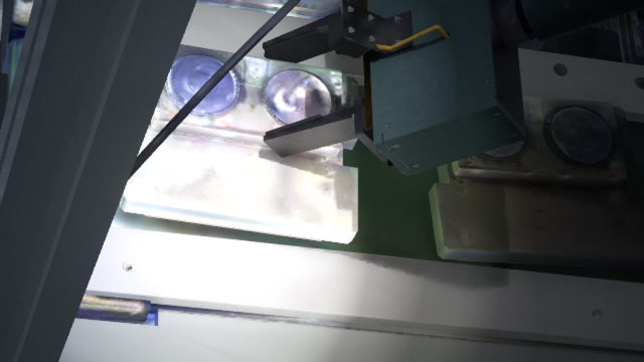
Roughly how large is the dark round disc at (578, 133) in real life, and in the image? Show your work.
True span ≈ 4.5 cm
Opposite edges: (552, 120), (610, 149)
Span in pixels = sqrt((610 - 552)^2 + (149 - 120)^2) = 65 px
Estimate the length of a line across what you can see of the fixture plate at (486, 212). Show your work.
True span ≈ 13.5 cm
Opposite edges: (438, 175), (626, 184)
Span in pixels = sqrt((626 - 438)^2 + (184 - 175)^2) = 188 px
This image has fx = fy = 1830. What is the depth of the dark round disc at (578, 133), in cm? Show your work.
Depth = focal length * true span / span in pixels = 1830 * 4.5 / 65 = 126.7 cm
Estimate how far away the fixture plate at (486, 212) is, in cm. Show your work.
Depth = focal length * true span / span in pixels = 1830 * 13.5 / 188 = 131.4 cm
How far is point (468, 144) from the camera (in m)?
1.119
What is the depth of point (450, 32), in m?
1.127
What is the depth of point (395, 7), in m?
1.159
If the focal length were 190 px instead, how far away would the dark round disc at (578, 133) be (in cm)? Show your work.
Depth = focal length * true span / span in pixels = 190 * 4.5 / 65 = 13.2 cm
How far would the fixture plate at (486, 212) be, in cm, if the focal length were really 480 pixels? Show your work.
Depth = focal length * true span / span in pixels = 480 * 13.5 / 188 = 34.5 cm
